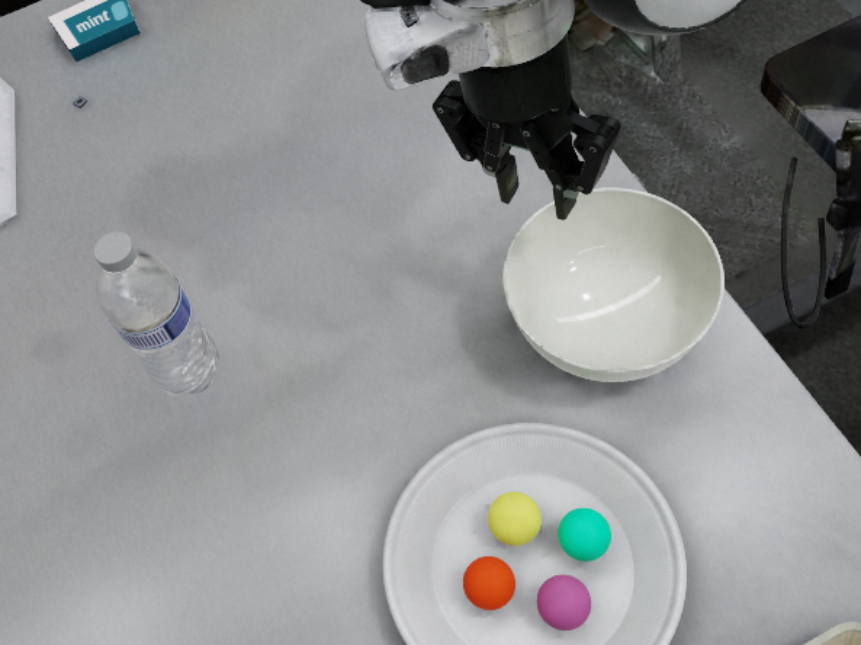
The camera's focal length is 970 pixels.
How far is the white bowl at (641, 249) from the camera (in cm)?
80.4
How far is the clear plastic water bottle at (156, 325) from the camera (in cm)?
77.9
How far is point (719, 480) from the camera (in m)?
0.760
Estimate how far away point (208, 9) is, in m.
1.129
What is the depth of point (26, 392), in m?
0.890
